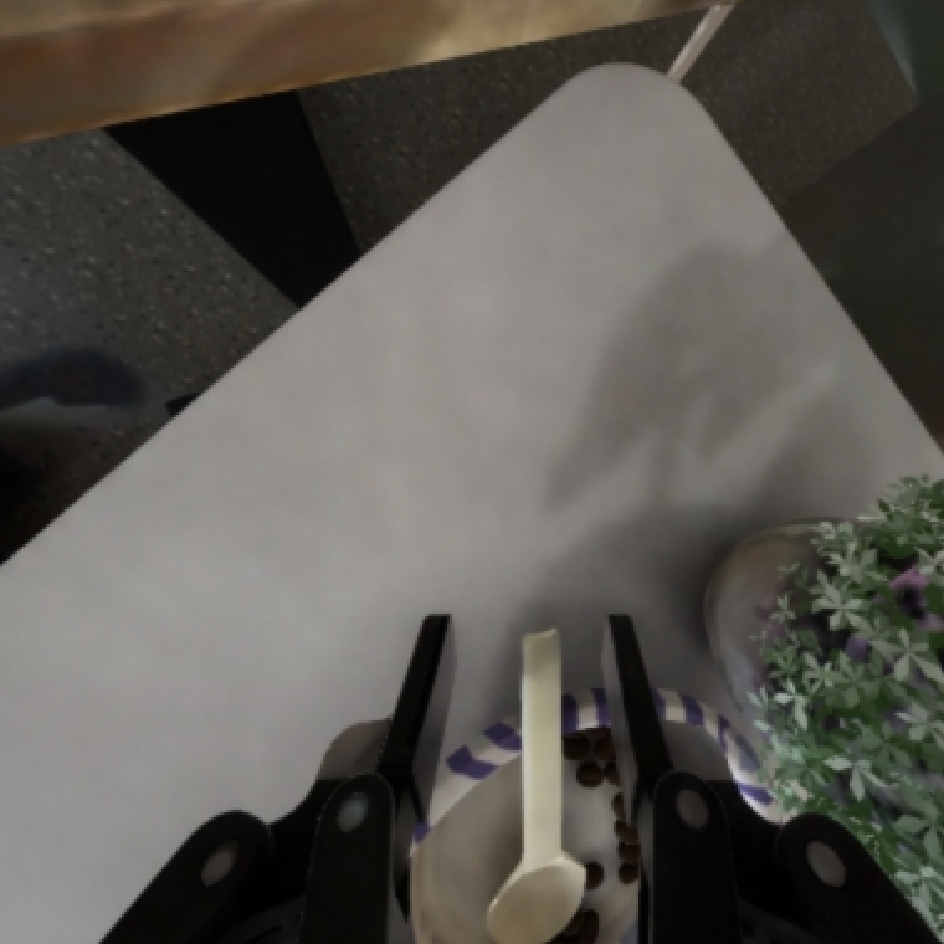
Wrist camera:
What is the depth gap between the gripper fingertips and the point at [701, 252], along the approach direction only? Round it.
10 cm
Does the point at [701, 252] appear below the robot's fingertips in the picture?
No
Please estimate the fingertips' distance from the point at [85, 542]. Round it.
13 cm
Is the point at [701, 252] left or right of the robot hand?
Right
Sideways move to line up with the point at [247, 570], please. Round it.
9 cm left
